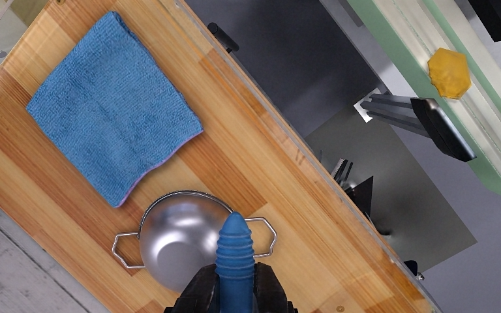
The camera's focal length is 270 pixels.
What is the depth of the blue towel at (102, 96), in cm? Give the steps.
Physical span: about 10.3 cm
Edges: (65, 56), (163, 163)
Span in pixels = sqrt((163 - 65)^2 + (163 - 56)^2) = 145 px
Depth = focal length * physical span / span in pixels = 270 * 10.3 / 145 = 19.2 cm
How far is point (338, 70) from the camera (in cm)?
65.7
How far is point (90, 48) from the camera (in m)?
0.187
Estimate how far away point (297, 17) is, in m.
0.636
